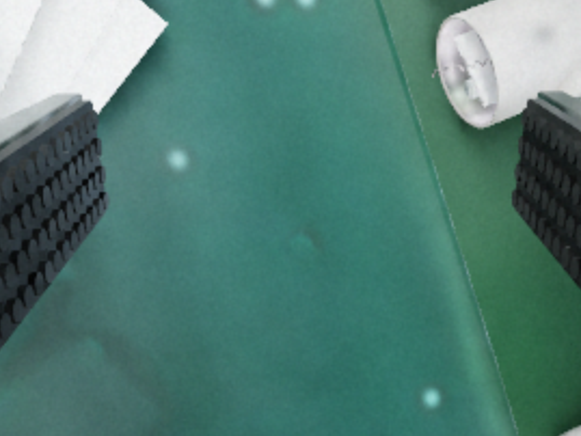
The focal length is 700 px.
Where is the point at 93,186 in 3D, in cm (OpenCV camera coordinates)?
(-3.3, -0.5, 12.1)

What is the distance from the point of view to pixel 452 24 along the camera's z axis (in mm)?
290

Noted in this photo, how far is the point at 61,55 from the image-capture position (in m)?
0.247

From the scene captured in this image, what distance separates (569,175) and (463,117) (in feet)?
0.674

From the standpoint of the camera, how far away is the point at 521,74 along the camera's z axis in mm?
267

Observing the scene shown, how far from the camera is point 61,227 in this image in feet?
0.341

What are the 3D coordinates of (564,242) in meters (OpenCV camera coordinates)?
(0.041, 0.004, 0.103)

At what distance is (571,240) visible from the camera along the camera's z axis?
101 millimetres

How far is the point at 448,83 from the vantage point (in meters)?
0.305

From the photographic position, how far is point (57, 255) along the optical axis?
10.2 centimetres

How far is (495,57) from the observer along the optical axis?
263 mm

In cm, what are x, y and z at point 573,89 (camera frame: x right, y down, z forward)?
(11.0, -4.9, 27.5)

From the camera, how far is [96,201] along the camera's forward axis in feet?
0.403
